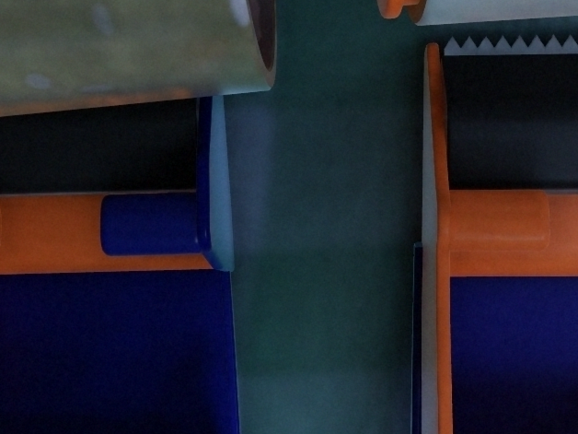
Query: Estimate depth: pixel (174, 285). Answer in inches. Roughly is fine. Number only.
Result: 9
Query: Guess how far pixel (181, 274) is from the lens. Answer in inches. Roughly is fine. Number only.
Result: 9
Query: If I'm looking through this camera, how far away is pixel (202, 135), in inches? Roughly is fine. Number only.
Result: 7
